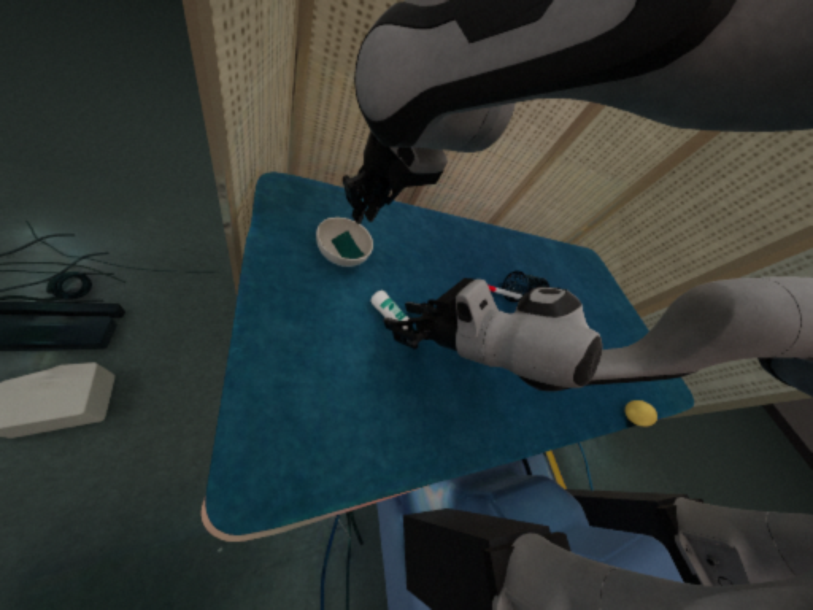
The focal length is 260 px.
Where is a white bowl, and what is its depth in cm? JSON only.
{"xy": [329, 227], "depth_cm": 57.9}
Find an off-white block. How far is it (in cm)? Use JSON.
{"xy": [62, 388], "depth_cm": 71.1}
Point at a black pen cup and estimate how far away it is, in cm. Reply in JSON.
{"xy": [527, 277], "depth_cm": 72.5}
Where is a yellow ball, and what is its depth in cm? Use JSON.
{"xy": [642, 415], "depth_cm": 68.0}
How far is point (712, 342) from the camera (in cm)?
34.9
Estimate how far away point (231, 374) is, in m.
0.40
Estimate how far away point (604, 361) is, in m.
0.43
